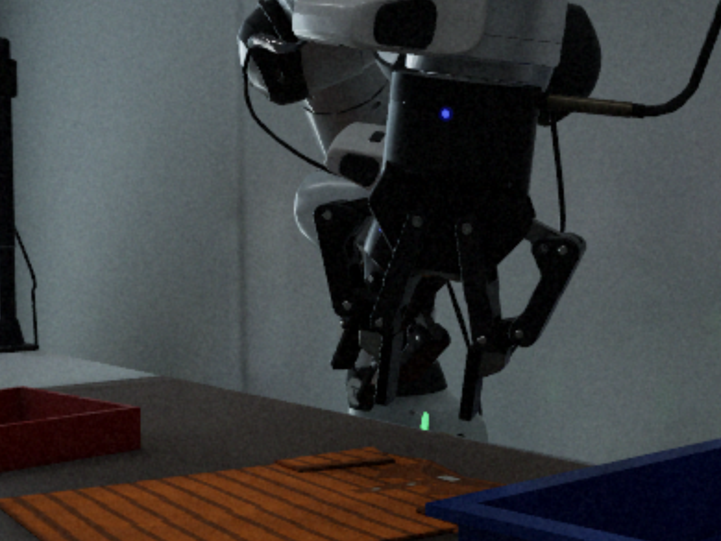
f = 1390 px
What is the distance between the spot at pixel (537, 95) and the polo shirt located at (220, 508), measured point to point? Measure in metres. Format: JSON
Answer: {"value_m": 0.54}
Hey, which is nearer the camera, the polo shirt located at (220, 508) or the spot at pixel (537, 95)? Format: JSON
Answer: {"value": "spot at pixel (537, 95)"}
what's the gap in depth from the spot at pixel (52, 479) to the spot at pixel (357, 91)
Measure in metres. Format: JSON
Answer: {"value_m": 0.31}
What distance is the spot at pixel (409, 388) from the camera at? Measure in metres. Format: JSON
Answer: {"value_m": 1.69}
